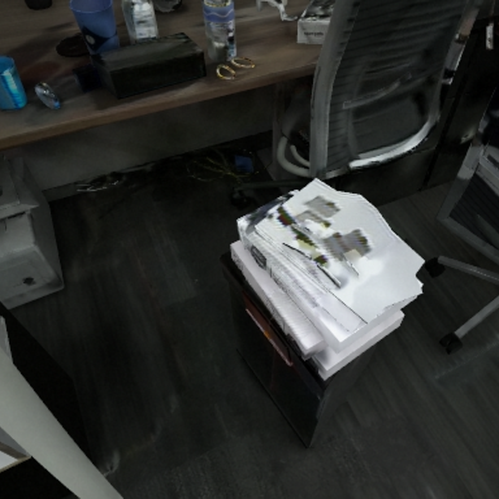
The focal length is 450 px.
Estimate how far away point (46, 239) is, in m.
1.52
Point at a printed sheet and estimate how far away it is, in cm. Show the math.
Pixel: (337, 231)
Endpoints: (287, 201), (398, 302)
Size in the image = √((398 − 287)² + (302 − 201)²) = 150 px
Physical size ≈ 30.5 cm
Distance = focal length × physical size / size in the image = 450 × 30.5 / 150 = 91.5 cm
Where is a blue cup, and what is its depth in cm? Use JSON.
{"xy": [4, 77], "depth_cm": 87.7}
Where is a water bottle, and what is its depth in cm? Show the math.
Pixel: (224, 40)
Endpoints: (205, 31), (235, 29)
Size in the image = √((235 − 205)² + (31 − 29)²) = 30 px
Physical size ≈ 6.8 cm
Distance = focal length × physical size / size in the image = 450 × 6.8 / 30 = 102.0 cm
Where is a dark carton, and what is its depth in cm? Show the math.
Pixel: (116, 69)
Endpoints: (100, 78), (203, 52)
Size in the image = √((203 − 100)² + (78 − 52)²) = 106 px
Physical size ≈ 22.9 cm
Distance = focal length × physical size / size in the image = 450 × 22.9 / 106 = 97.2 cm
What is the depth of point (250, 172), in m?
1.97
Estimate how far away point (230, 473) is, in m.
1.25
